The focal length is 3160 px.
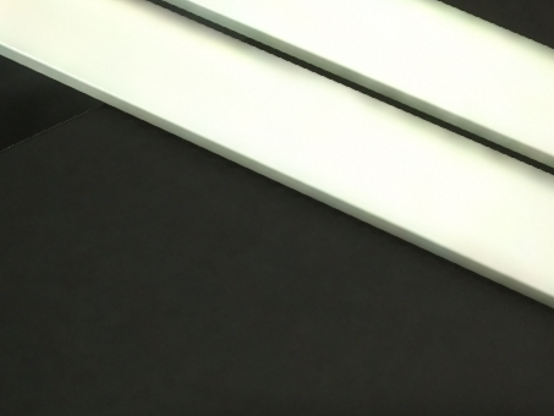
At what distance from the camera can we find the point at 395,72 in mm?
510

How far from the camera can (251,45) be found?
514 millimetres

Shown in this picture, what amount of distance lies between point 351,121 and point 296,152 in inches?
0.41

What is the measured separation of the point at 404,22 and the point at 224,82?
3.1 cm

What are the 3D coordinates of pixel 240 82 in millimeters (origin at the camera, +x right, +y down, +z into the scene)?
(-6, -20, 510)

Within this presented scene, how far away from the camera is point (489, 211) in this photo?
495mm

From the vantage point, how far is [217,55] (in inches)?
20.21

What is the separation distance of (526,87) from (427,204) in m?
0.03

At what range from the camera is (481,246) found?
1.612 feet

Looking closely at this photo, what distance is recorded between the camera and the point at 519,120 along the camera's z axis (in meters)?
0.50

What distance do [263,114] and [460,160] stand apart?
0.03 meters

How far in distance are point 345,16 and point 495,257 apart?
2.07 inches

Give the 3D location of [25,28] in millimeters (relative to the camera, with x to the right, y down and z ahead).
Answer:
(-41, -29, 518)

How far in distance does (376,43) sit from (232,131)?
2.9 cm

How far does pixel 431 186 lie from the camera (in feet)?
1.63

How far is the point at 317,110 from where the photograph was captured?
1.662 feet

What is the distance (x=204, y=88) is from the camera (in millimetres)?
510

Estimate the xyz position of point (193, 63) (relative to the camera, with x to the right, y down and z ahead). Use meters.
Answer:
(-0.013, -0.024, 0.513)
